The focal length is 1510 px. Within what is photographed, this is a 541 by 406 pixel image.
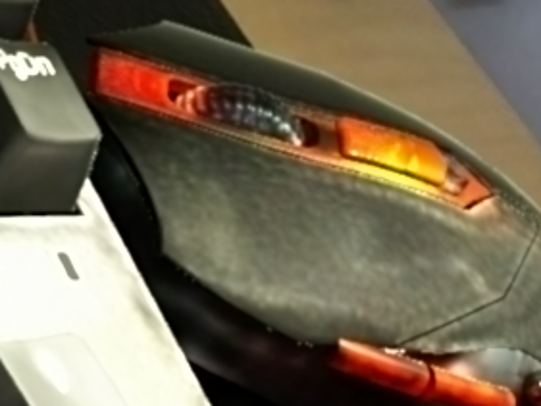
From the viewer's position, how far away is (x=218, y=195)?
20.4 cm

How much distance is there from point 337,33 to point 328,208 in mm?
162

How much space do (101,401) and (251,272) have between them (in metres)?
0.051

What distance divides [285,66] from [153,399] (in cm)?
8.2

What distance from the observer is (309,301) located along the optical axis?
0.200m

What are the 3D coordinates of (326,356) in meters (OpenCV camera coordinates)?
(0.008, 0.021, 0.203)

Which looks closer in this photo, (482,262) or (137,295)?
(137,295)

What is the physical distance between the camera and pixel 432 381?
0.207 meters

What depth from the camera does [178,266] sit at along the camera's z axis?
196mm

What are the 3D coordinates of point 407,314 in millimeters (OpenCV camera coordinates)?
(19, 15, 207)

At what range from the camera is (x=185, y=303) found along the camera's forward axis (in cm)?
20.2

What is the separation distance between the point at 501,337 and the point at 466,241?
15 mm

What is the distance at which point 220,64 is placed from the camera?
9.04 inches

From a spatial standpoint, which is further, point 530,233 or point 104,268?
point 530,233

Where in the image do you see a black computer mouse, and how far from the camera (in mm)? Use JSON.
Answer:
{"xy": [301, 304], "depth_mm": 200}

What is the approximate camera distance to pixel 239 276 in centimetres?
19.8

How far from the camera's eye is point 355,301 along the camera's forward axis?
0.667 ft
